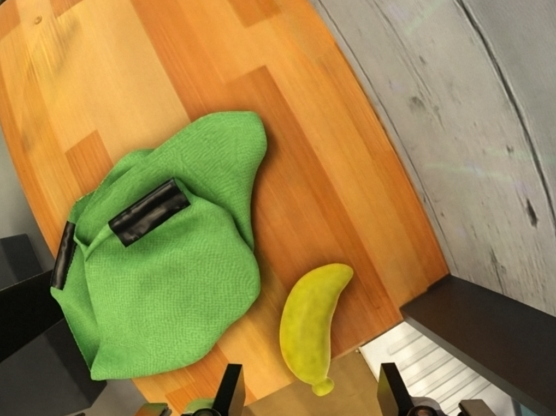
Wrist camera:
Tell me the distance between the camera and the yellow toy food @ x=309, y=354. I need it in m. Leave out the unit.
=> 0.189
Camera distance of the green towel @ x=143, y=306 in m? Leave out the unit.
=> 0.195
Can you tell how far pixel x=93, y=84 is from the camera in m? Leave out the unit.
=> 0.206
Calculate the distance from the green towel @ x=143, y=306 to the yellow toy food @ x=309, y=354. I need it in m. Leave out the unit.
=> 0.106
I'd like the distance from the camera to pixel x=200, y=59. I need it in m. Leave out the unit.
=> 0.209
Depth of pixel x=434, y=181 minus depth of pixel x=510, y=113 in m? Leave out the unit.
=> 0.085
what is distance of pixel x=404, y=368 to the camera
I need it in m. Leave out the unit.
=> 0.227
